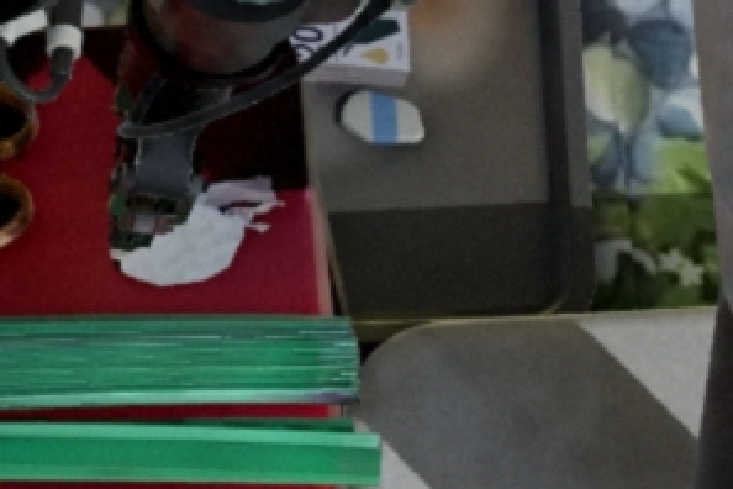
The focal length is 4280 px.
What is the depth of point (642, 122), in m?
2.741
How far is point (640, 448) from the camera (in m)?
2.357
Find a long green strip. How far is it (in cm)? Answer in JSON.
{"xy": [95, 455], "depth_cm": 210.5}
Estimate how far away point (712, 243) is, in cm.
270.6
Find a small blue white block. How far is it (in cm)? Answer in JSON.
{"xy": [391, 122], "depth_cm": 273.3}
